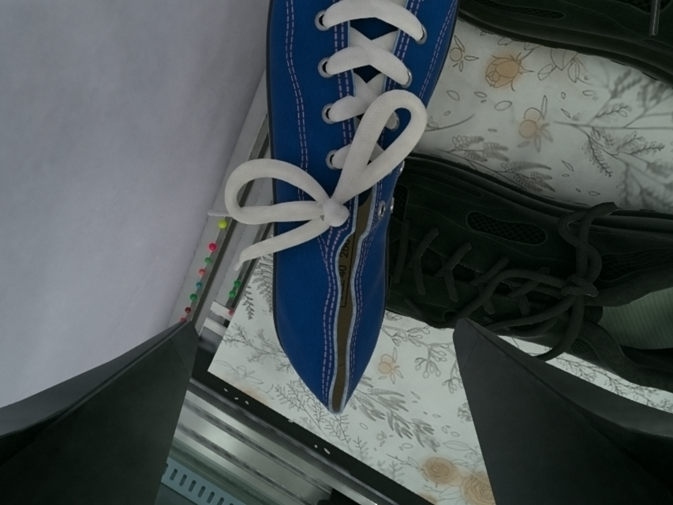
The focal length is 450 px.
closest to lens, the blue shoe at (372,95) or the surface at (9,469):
surface at (9,469)
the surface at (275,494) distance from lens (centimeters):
43
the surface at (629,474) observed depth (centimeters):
7
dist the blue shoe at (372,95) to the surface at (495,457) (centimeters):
13
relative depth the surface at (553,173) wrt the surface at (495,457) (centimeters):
16
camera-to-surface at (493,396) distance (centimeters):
12
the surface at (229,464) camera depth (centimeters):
43
